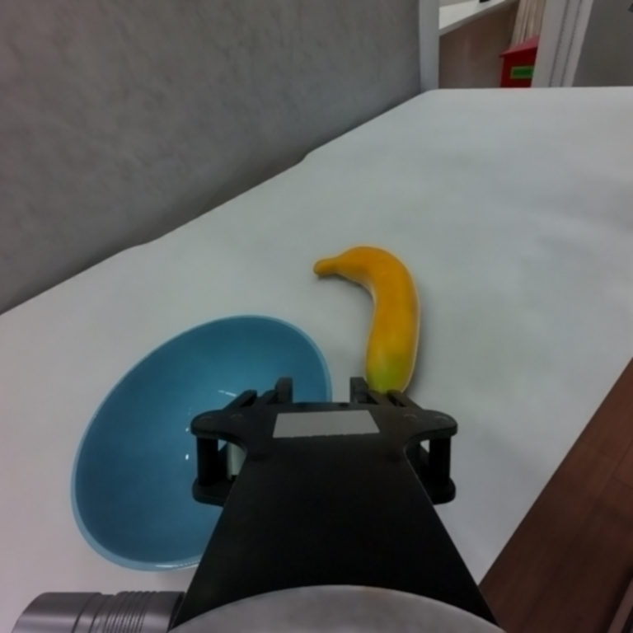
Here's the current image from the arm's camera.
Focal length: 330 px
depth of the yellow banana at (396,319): 24.9 centimetres.
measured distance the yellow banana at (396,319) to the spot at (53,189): 51.4 centimetres.
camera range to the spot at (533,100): 61.7 centimetres.
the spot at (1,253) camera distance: 45.7 centimetres.
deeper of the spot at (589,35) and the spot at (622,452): The spot at (589,35).
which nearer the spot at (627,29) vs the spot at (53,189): The spot at (53,189).
